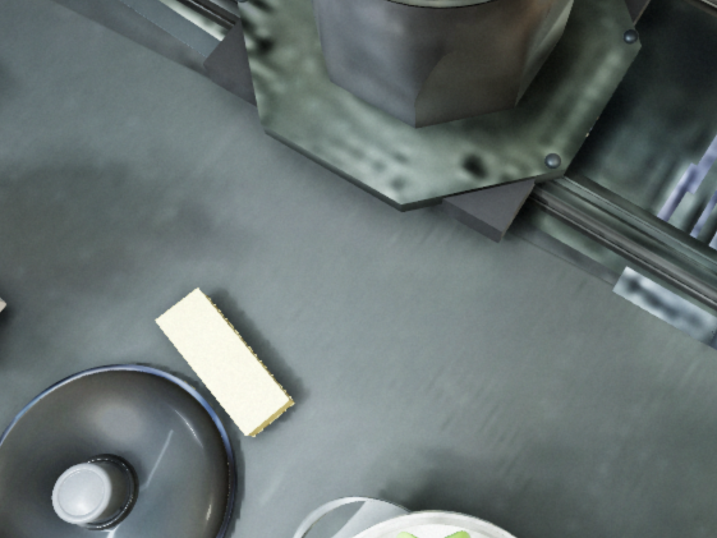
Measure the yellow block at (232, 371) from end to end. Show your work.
True size ≈ 7.8 cm
Endpoints: (177, 303), (272, 421)
Apparent size = √((272 − 177)² + (421 − 303)²) = 151 px
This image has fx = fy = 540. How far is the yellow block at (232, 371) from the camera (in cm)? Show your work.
Depth = focal length × true size ÷ apparent size = 540 × 7.8 ÷ 151 = 27.9 cm
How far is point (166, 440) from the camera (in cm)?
25.9
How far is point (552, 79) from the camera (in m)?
0.282
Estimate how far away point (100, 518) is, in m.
0.240
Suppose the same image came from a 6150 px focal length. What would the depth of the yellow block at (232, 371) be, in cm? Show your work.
Depth = focal length × true size ÷ apparent size = 6150 × 7.8 ÷ 151 = 317.7 cm
